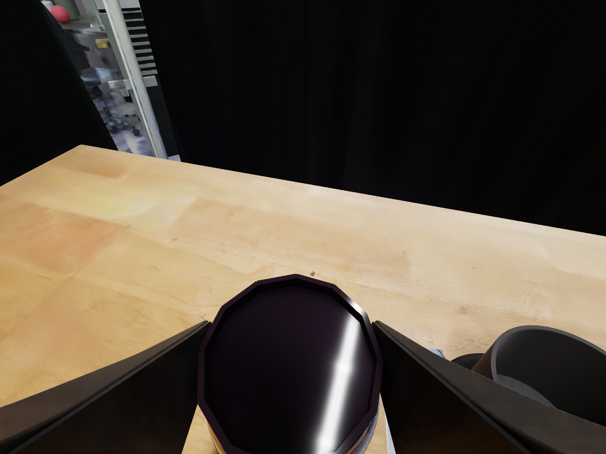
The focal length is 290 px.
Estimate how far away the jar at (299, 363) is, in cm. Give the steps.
True size ≈ 5.9 cm
Edge pixels: (197, 363), (383, 363)
Size in pixels = 383 - 197 = 186 px
Distance from the camera = focal length · true size / size in pixels = 290 · 5.9 / 186 = 9.2 cm
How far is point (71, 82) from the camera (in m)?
0.551
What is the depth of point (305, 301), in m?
0.112
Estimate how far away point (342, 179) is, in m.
0.683
